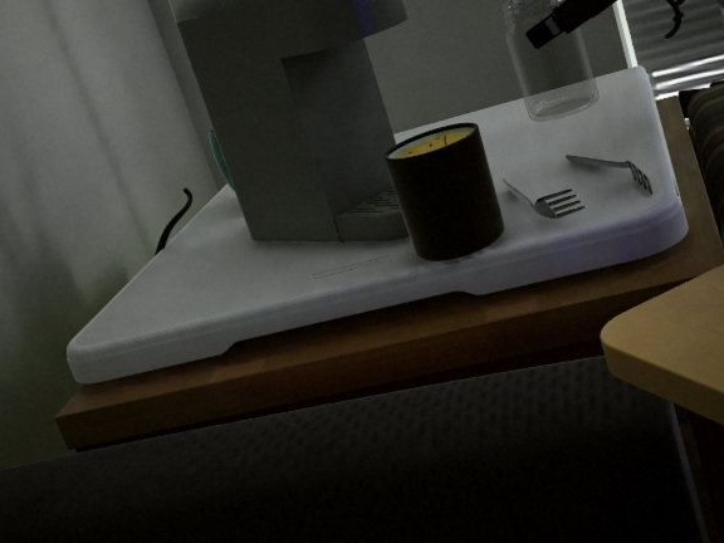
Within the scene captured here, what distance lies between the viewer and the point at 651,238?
0.963 meters

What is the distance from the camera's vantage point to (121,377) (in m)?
1.134

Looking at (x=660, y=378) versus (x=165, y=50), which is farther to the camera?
(x=165, y=50)

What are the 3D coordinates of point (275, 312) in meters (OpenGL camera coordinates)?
(-0.080, -0.038, -1.051)

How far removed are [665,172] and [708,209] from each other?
5.2 centimetres

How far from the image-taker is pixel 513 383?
2.917 feet

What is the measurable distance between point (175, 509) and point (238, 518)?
0.054 meters

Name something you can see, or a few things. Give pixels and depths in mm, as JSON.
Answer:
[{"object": "coffee maker drip tray", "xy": [389, 221], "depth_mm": 1103}, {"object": "silver fork", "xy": [544, 209], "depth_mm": 1013}, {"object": "dark brown tapered cup", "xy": [433, 208], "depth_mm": 987}]

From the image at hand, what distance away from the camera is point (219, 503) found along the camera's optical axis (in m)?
0.896

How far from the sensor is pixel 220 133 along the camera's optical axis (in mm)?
1233

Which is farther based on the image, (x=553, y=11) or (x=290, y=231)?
(x=290, y=231)

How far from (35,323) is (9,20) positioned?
436mm

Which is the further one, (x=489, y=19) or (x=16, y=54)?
(x=489, y=19)

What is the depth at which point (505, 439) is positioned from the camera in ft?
2.738

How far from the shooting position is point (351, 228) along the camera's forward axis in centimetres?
114.1

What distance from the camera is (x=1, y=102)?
1.503 m

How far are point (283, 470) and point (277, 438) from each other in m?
0.041

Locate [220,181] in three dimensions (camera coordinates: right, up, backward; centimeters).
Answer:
(-26.7, 16.9, -214.1)
